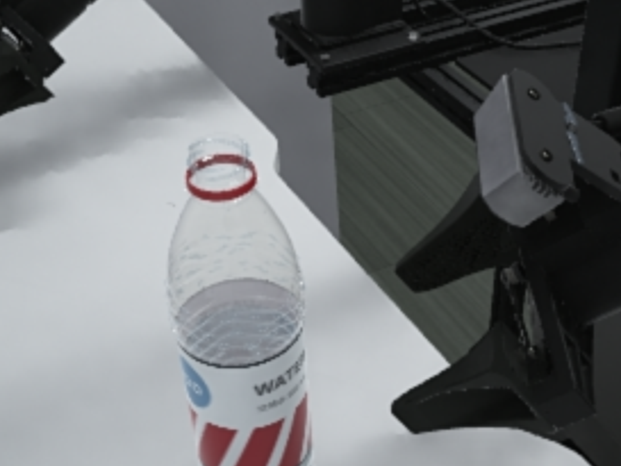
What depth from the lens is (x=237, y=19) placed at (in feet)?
4.09

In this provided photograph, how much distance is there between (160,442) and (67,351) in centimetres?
10.9

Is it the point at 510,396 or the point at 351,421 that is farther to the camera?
the point at 351,421

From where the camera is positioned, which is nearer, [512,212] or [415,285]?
[512,212]

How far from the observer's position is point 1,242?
0.74 m

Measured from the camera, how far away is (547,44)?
3.151ft

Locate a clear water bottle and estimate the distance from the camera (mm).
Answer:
(221,348), 438 mm

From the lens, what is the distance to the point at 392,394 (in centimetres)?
59.9

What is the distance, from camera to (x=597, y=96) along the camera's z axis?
69.0 cm

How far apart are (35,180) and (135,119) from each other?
0.12 m

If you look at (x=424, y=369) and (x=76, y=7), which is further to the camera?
(x=76, y=7)

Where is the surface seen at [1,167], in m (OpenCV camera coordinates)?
(-0.262, -0.056, 0.829)

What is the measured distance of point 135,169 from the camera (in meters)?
0.82

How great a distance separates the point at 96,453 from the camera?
1.882 ft

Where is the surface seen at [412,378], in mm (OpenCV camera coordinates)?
(65, 93, 609)

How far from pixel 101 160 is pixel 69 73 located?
168 millimetres

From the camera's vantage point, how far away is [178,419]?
59.2cm

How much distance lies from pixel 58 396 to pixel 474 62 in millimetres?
538
